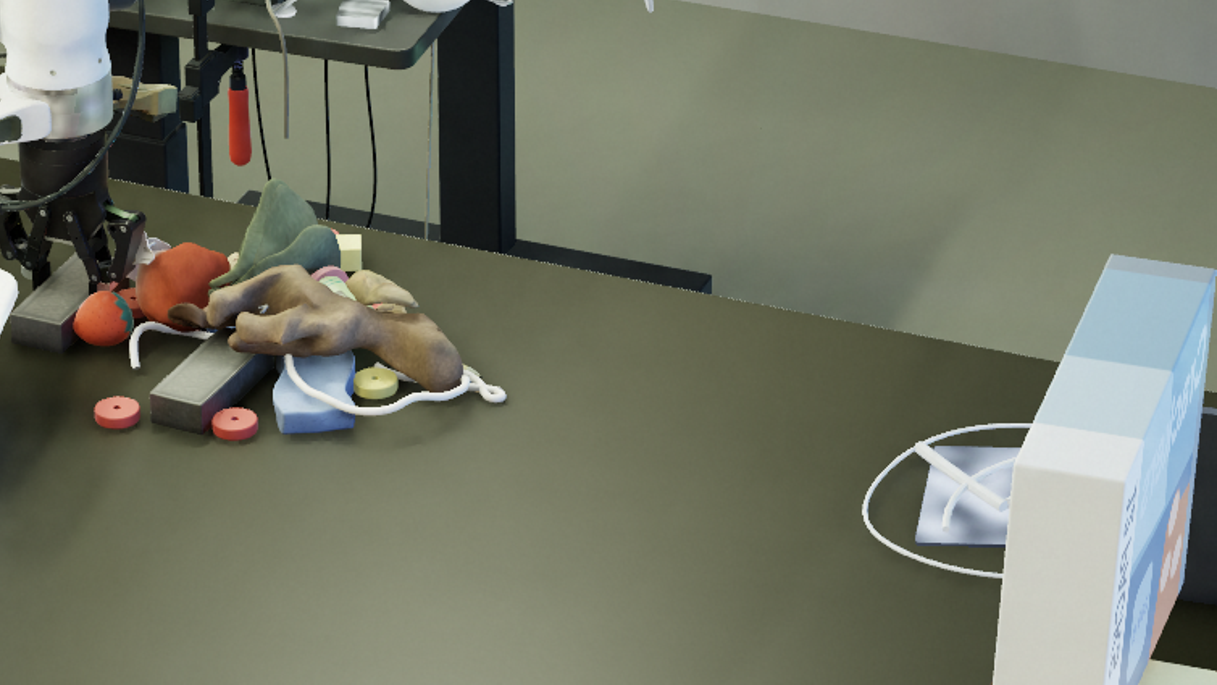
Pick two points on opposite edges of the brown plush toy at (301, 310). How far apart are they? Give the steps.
Physical size ≈ 20.0 cm
Edge pixels: (213, 292), (450, 341)
Apparent size = √((450 − 213)² + (341 − 292)²) = 242 px
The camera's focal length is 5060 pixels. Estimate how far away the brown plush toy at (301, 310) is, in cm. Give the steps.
Depth = focal length × physical size / apparent size = 5060 × 20.0 / 242 = 418.2 cm
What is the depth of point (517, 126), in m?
6.240
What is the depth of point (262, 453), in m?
4.102
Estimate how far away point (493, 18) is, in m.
5.550
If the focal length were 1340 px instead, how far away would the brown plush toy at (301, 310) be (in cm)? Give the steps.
Depth = focal length × physical size / apparent size = 1340 × 20.0 / 242 = 110.7 cm
